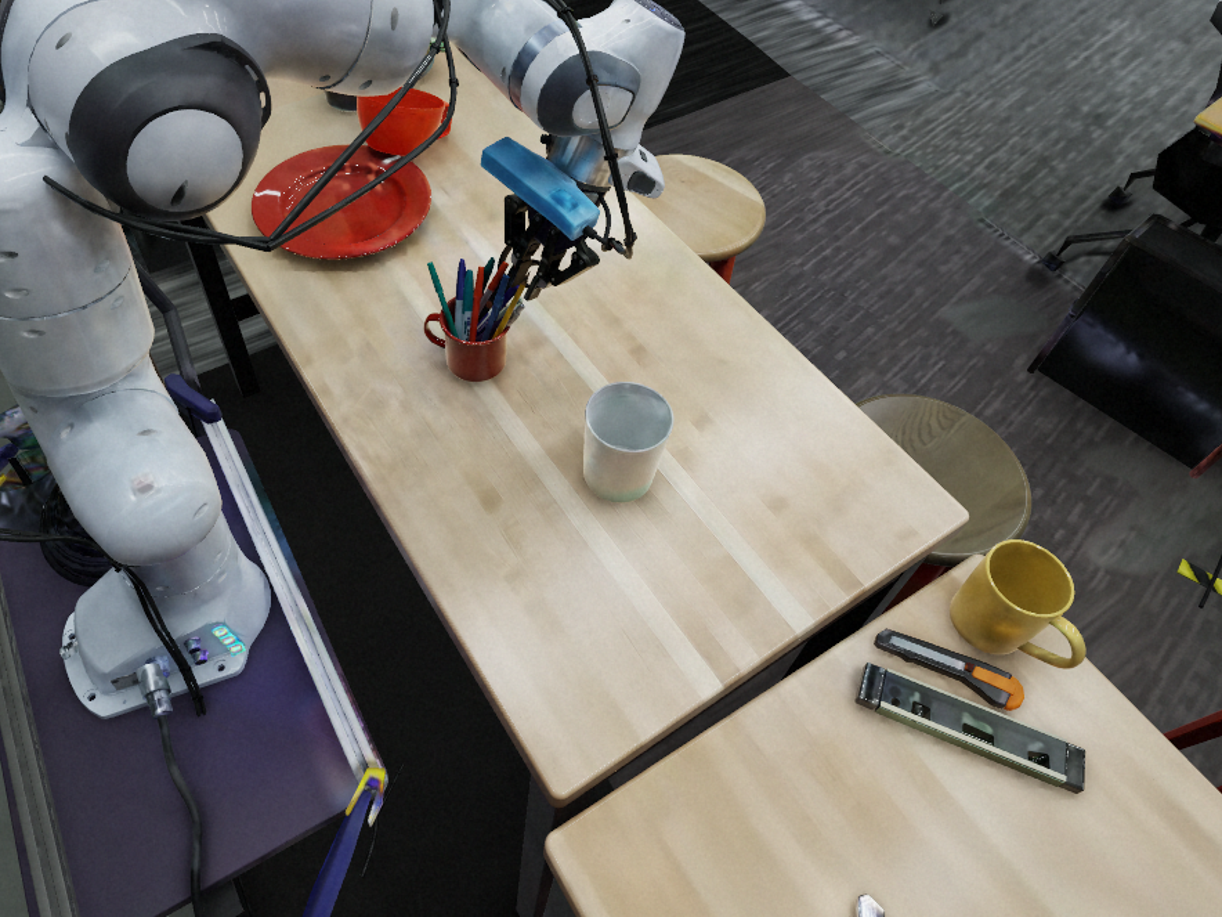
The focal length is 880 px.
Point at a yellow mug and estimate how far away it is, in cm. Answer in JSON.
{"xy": [1012, 577], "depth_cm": 95.0}
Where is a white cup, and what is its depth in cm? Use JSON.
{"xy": [626, 440], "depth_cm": 107.0}
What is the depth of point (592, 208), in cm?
86.2
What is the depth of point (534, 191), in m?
0.87
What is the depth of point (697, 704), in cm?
89.0
